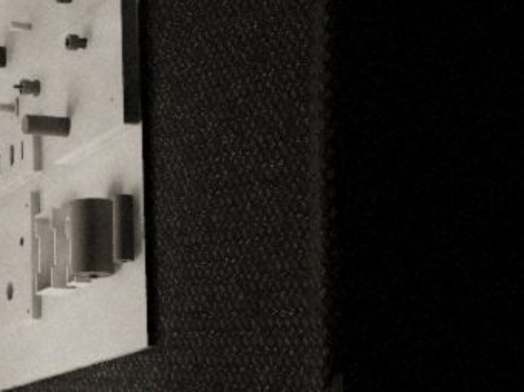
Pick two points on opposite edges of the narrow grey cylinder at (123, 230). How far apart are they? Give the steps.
True span: about 5.1 cm
Edges: (123, 194), (123, 261)
Apparent span = 261 - 194 = 67 px
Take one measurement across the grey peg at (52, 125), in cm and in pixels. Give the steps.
True span: about 4.0 cm
Edges: (21, 124), (71, 127)
Apparent span = sqrt((71 - 21)^2 + (127 - 124)^2) = 50 px
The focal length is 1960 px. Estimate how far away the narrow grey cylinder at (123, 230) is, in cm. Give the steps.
Distance from the camera = focal length * true span / apparent span = 1960 * 5.1 / 67 = 149.2 cm
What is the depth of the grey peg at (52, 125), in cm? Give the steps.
Distance from the camera = focal length * true span / apparent span = 1960 * 4.0 / 50 = 156.8 cm
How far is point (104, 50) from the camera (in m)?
1.516
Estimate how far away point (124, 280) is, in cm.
148.4
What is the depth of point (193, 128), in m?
1.401
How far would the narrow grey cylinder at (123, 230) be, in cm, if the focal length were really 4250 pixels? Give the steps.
Distance from the camera = focal length * true span / apparent span = 4250 * 5.1 / 67 = 323.5 cm
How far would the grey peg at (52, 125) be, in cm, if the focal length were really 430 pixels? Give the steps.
Distance from the camera = focal length * true span / apparent span = 430 * 4.0 / 50 = 34.4 cm
